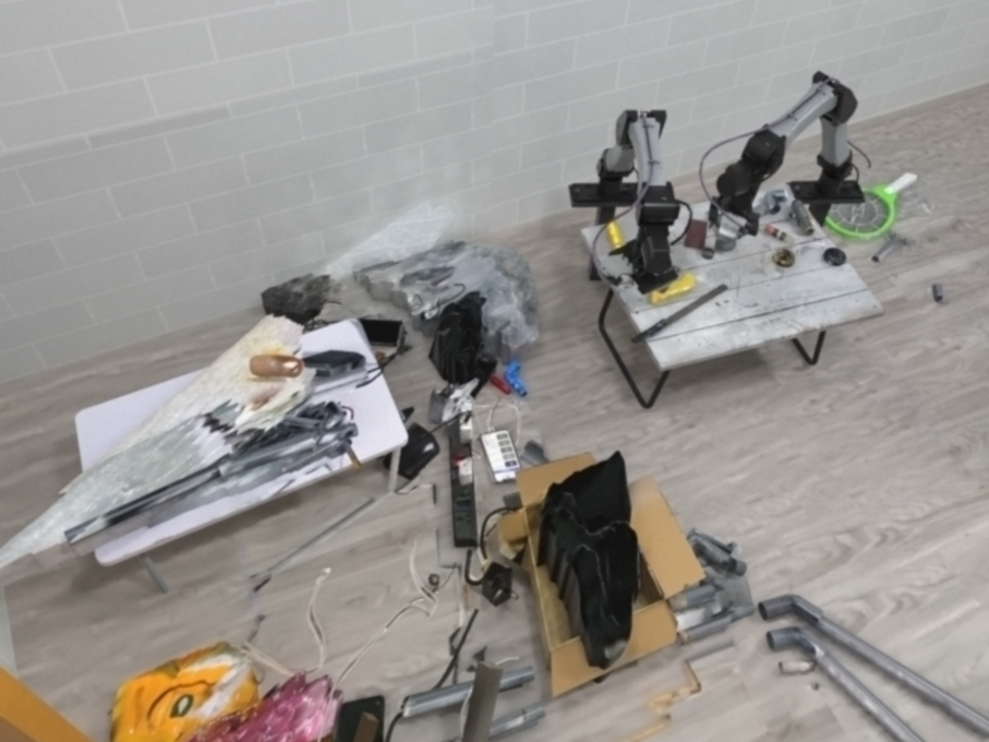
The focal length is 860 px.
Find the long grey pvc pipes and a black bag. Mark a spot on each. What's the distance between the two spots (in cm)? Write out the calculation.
Long grey pvc pipes: pixel (857, 691), depth ≈ 182.0 cm
Black bag: pixel (580, 509), depth ≈ 190.5 cm
Difference across the image ≈ 69.1 cm
Depth difference = 190.5 - 182.0 = 8.5 cm
Total distance = √(difference across the image² + depth difference²) = √(69.1² + 8.5²) = 69.6 cm
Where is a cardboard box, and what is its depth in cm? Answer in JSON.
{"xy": [544, 602], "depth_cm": 191.9}
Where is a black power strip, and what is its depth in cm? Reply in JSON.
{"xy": [461, 539], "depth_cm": 196.4}
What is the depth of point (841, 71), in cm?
291.3
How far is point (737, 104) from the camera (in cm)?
277.6
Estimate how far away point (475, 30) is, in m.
2.102
